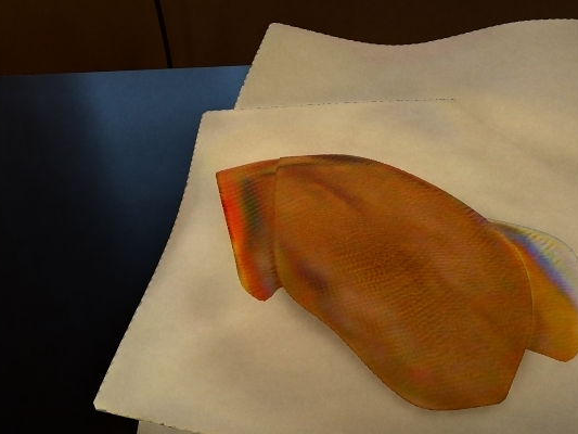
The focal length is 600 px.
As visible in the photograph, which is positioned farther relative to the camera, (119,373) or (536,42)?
(536,42)

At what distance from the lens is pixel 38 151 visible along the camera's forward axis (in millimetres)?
207

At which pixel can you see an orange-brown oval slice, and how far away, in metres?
(360,250), 0.141 metres

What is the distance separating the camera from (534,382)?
0.12 metres

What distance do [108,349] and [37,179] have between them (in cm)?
7.9

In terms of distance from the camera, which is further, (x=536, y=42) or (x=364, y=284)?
(x=536, y=42)

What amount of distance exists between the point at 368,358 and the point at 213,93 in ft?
0.45

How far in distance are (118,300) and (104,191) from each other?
4.7 centimetres

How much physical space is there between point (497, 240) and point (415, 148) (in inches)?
1.97

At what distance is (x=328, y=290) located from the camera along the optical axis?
135 millimetres

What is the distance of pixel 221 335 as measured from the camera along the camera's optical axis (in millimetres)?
133

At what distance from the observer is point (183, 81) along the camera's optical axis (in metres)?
0.23

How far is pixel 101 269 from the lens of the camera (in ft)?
0.53

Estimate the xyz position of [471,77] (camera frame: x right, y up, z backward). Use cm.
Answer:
(6.4, 4.9, -21.2)

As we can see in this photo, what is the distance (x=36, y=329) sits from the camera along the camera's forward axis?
0.15m

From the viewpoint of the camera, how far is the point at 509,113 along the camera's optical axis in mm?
196

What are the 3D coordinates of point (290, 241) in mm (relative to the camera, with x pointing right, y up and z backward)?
(0, -6, -148)

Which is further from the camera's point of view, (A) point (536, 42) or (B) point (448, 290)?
(A) point (536, 42)
